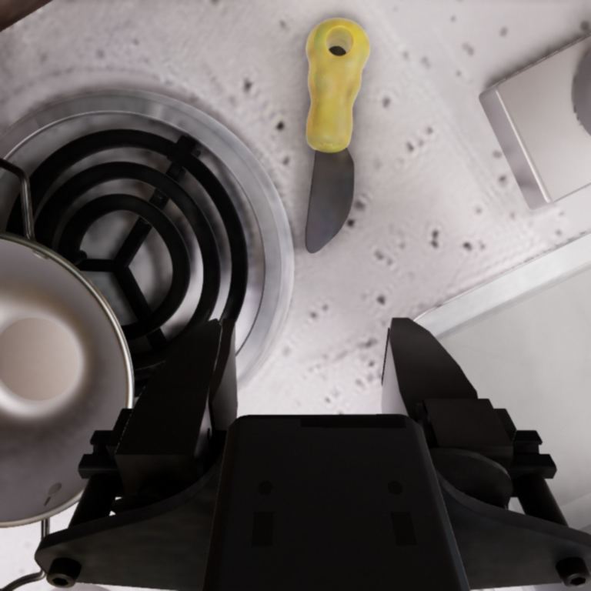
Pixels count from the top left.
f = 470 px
Operator: Estimate the distance from the camera to point (x=351, y=11). Use inches.
Robot: 7
Operator: Camera-to-knife at (x=328, y=127) range? Use inches.
Robot: 7
Operator: Depth to point (x=252, y=87), please. Use inches.
Robot: 7
Operator: Estimate the real-world distance between point (x=378, y=321) and point (x=225, y=14). Use inches.
Robot: 5
